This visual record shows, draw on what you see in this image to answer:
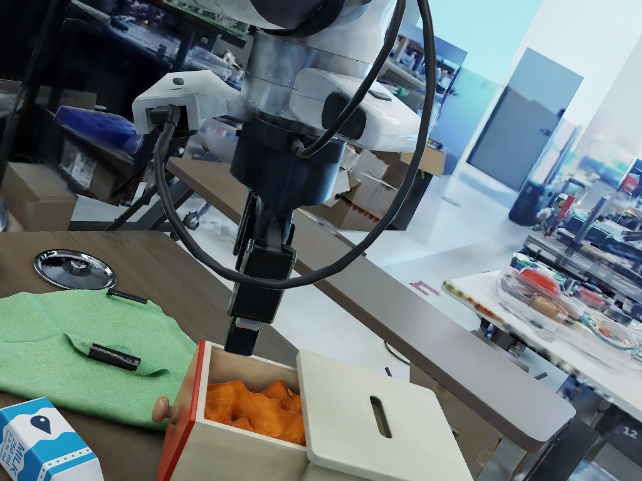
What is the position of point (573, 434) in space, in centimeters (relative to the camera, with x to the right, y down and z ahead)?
(27.4, 21.1, 66.3)

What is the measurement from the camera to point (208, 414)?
0.510 meters

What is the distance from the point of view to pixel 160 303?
2.550 ft

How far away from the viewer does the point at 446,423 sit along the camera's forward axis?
0.581 metres

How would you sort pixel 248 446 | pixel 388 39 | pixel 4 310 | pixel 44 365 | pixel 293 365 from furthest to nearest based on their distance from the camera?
pixel 293 365 > pixel 4 310 > pixel 44 365 > pixel 248 446 > pixel 388 39

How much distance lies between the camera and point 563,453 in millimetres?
657

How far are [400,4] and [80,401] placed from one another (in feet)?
1.450

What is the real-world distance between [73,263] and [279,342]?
0.277 metres

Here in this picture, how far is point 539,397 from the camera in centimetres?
68.5

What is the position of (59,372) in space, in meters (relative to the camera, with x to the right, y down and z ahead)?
(-0.247, 0.125, 0.579)

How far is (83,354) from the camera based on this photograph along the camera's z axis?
622 millimetres

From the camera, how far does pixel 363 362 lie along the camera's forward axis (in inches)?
92.91

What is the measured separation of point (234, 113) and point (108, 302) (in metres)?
0.406

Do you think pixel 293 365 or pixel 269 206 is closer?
pixel 269 206

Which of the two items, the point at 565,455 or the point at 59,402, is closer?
the point at 59,402

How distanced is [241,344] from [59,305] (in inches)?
12.71

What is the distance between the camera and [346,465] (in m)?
0.466
